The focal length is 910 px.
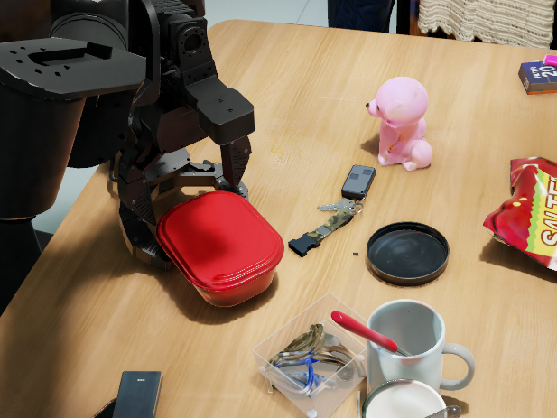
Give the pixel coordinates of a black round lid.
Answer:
[405,263]

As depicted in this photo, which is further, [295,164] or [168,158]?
[295,164]

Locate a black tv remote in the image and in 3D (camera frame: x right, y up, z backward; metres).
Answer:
[138, 395], at (-0.145, -0.194, -0.945)

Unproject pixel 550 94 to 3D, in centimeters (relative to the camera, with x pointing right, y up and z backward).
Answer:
(39.9, 16.8, -133.9)

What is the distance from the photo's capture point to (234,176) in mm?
1110

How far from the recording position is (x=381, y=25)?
1.65 metres

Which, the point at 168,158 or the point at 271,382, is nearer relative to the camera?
the point at 271,382

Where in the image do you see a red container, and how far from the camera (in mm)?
[246,290], 1043 mm

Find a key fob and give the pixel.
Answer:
(350, 188)

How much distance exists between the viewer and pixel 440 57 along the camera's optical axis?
1.43 metres

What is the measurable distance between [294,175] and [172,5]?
0.36 m

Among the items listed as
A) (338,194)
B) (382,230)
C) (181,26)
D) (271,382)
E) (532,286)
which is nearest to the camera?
(181,26)

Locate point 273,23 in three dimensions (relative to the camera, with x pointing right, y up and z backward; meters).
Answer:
(-0.009, 0.317, -1.550)

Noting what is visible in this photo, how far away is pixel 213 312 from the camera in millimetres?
1063

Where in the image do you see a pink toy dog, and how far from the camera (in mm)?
(408, 140), 1216 mm

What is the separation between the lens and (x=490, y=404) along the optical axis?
0.94m

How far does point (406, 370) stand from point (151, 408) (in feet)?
0.86

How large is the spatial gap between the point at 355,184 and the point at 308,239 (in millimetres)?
116

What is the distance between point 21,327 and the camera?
1067 mm

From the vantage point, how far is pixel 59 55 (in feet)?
2.25

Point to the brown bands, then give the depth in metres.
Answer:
(309, 342), 0.995 metres

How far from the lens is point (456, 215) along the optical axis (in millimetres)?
1158

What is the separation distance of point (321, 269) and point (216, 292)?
146 mm
